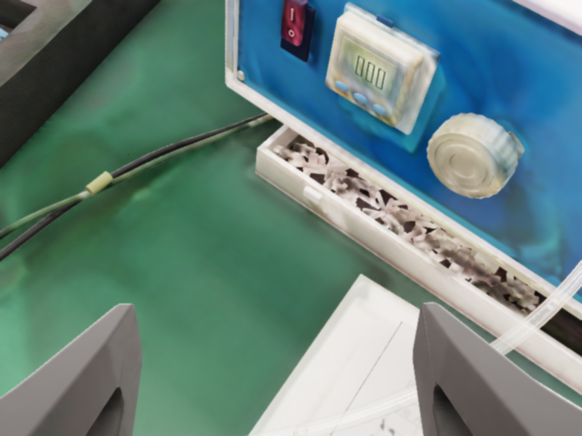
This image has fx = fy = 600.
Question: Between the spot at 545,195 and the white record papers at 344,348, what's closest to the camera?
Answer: The spot at 545,195.

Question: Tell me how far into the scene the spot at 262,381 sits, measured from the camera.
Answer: Approximately 23 centimetres.

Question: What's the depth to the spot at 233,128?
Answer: Approximately 30 centimetres.

